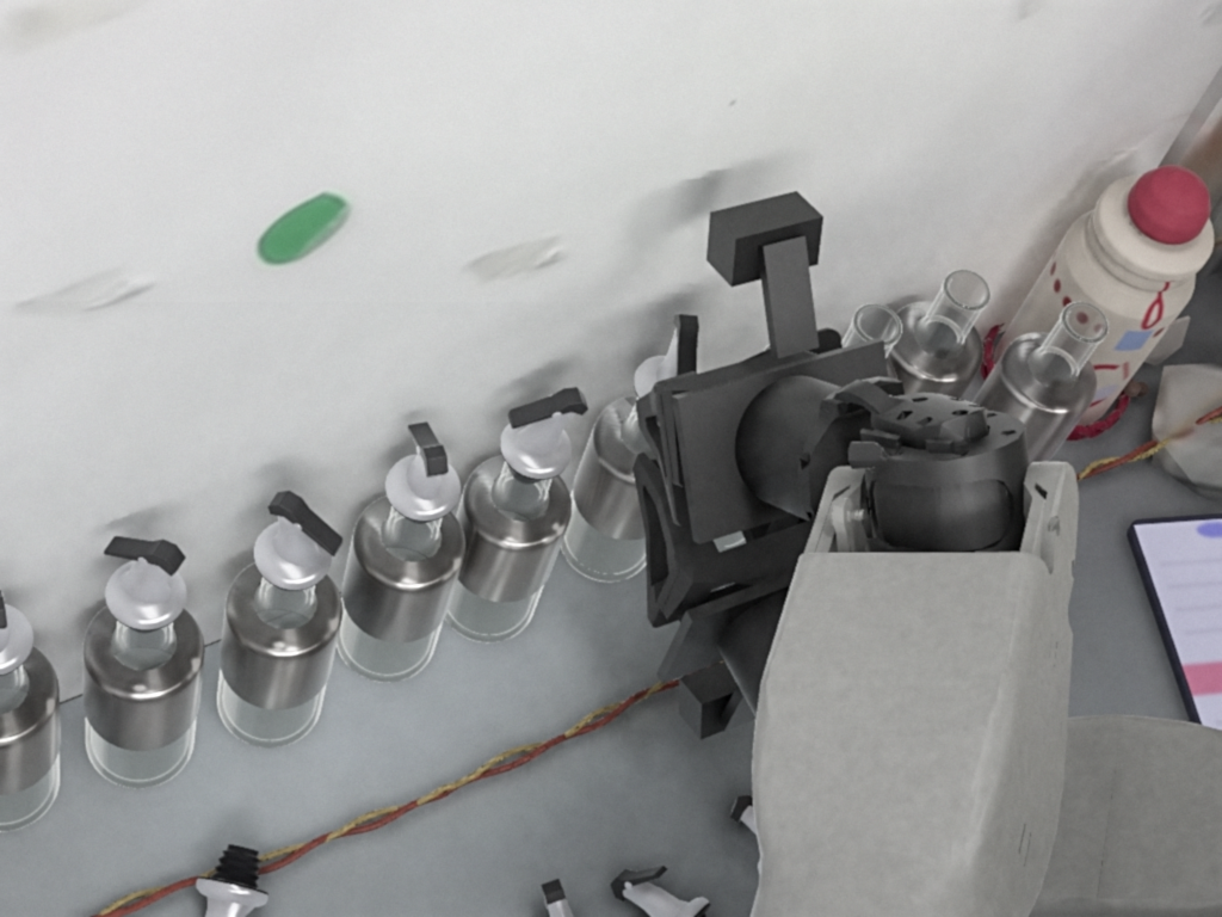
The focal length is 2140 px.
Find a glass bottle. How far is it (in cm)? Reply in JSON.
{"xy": [152, 720], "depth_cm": 96.2}
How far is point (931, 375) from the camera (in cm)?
112.3
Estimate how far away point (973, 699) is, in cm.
71.6
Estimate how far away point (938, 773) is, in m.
0.706
